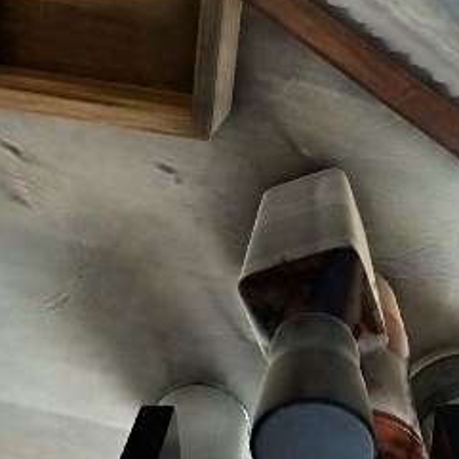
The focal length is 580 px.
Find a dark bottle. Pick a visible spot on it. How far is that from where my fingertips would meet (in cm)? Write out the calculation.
Where the fingertips would meet: at (305, 429), depth ≈ 13.0 cm
Dark bottle: at (288, 250), depth ≈ 17.9 cm
Forward = object depth - fingertip depth = 17.9 - 13.0 = 4.9 cm
Right of the fingertips ≈ -0.5 cm
Down from the fingertips ≈ -3.9 cm
Total distance = √(forward² + right² + down²) = √(4.9² + (-0.5)² + (-3.9)²) = 6.3 cm
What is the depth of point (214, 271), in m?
0.27
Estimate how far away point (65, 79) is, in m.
0.22
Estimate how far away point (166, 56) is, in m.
0.23
